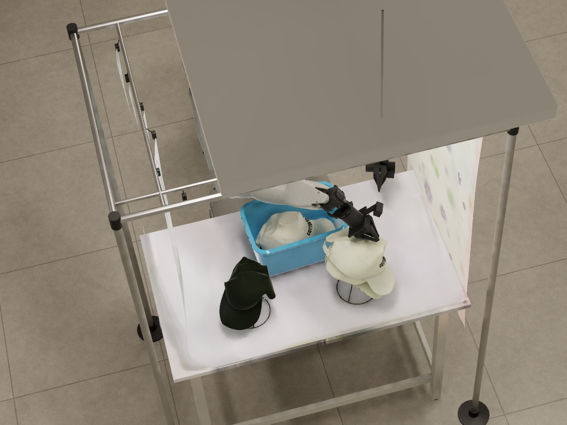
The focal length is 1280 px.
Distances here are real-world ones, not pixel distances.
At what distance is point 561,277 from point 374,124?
3.144 metres

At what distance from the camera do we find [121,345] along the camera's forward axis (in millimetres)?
5106

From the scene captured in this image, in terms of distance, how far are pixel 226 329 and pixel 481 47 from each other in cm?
213.4

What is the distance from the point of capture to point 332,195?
13.066ft

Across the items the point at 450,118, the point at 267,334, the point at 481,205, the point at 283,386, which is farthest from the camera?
the point at 481,205

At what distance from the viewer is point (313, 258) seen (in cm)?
435.5

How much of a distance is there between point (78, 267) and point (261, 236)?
1266 millimetres

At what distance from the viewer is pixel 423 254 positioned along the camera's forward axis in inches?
172.93

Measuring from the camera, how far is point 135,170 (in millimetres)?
5637

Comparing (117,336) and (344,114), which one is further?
(117,336)

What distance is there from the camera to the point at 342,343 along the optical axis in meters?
5.054

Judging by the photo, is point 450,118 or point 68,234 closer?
point 450,118

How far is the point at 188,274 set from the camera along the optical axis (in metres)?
4.399

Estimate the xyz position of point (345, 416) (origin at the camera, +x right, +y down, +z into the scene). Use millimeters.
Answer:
(235, 778, 4864)

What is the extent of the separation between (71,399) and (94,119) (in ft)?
5.737

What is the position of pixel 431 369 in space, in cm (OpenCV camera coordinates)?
(55.0, 58.5, 473.9)

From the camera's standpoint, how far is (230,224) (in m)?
4.516
